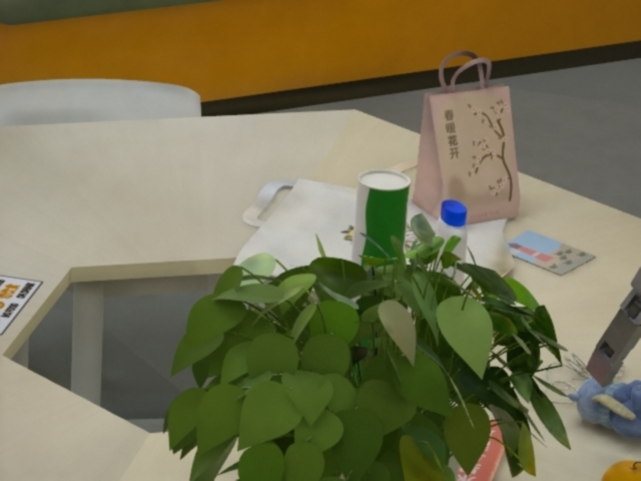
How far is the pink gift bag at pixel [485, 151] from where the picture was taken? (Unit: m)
about 4.16 m

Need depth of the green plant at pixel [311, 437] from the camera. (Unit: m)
about 2.88 m

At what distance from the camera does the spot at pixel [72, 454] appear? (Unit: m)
about 3.37 m

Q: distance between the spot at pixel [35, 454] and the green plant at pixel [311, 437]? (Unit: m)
about 0.61 m

